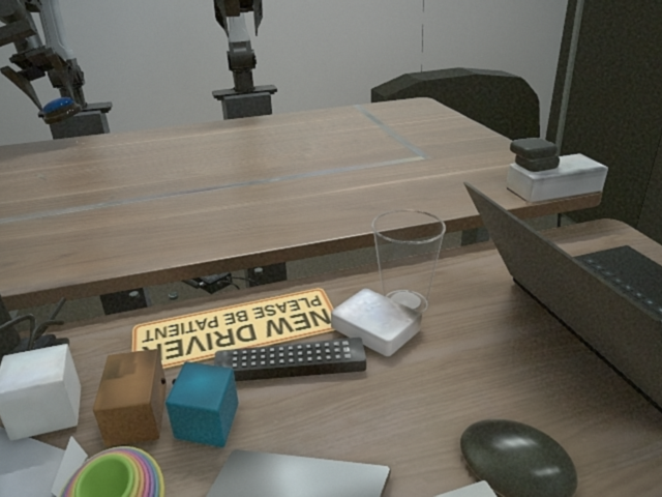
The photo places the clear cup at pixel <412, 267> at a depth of 66.8 centimeters.
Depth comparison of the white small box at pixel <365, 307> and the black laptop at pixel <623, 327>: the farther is the white small box.
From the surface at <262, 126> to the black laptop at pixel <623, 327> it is 102.4 centimeters.
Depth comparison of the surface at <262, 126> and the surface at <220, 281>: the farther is the surface at <220, 281>.
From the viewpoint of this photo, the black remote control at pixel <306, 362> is 62.0 centimeters away.
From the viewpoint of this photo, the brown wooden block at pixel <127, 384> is 54.8 centimeters away.
